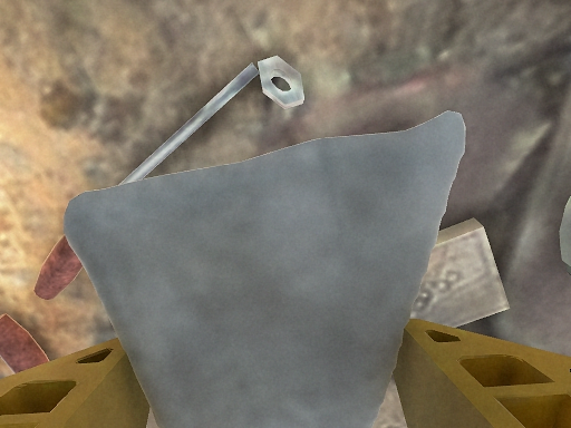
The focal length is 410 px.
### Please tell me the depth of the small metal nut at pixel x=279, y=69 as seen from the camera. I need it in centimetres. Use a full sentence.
From the viewpoint of this photo, the small metal nut at pixel x=279, y=69 is 17.7 centimetres away.

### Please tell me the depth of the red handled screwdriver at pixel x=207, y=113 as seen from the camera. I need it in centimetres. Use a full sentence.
From the viewpoint of this photo, the red handled screwdriver at pixel x=207, y=113 is 18.9 centimetres away.

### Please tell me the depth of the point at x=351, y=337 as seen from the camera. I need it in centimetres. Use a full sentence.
From the viewpoint of this photo, the point at x=351, y=337 is 8.5 centimetres away.

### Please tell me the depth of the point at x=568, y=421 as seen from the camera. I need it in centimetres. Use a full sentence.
From the viewpoint of this photo, the point at x=568, y=421 is 6.2 centimetres away.

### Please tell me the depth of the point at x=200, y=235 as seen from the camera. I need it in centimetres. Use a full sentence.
From the viewpoint of this photo, the point at x=200, y=235 is 7.3 centimetres away.

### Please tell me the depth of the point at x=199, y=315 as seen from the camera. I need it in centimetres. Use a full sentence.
From the viewpoint of this photo, the point at x=199, y=315 is 8.2 centimetres away.

